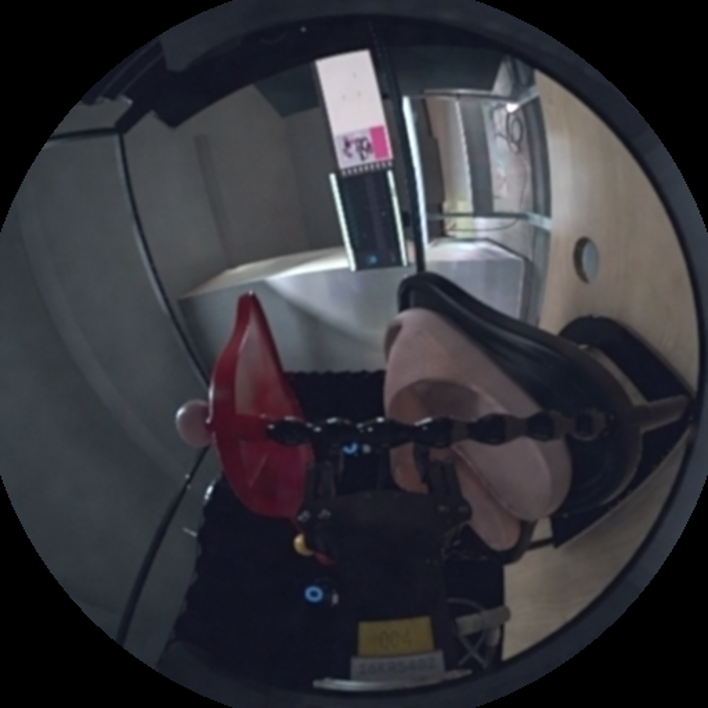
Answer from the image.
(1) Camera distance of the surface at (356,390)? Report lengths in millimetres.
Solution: 1659 millimetres.
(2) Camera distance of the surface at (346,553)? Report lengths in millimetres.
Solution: 89 millimetres.
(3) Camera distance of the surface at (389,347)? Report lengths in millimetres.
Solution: 320 millimetres.
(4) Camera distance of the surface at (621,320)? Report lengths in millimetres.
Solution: 143 millimetres.
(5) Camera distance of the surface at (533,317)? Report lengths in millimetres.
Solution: 1368 millimetres.
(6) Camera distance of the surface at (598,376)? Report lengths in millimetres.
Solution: 91 millimetres.
